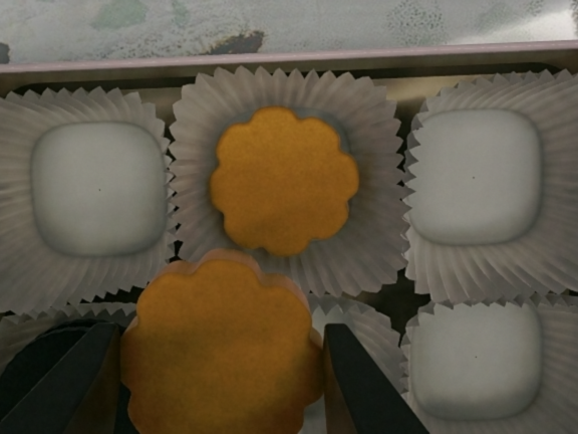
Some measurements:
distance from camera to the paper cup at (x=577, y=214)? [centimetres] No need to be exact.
Around 19 centimetres.
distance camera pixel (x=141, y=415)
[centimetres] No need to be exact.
Around 13 centimetres.
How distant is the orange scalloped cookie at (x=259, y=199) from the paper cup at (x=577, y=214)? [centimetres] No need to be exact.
Around 9 centimetres.
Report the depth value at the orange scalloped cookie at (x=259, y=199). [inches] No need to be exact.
Around 7 inches.
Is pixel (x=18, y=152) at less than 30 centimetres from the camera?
Yes.
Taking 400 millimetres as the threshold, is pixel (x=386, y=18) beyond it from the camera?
No.
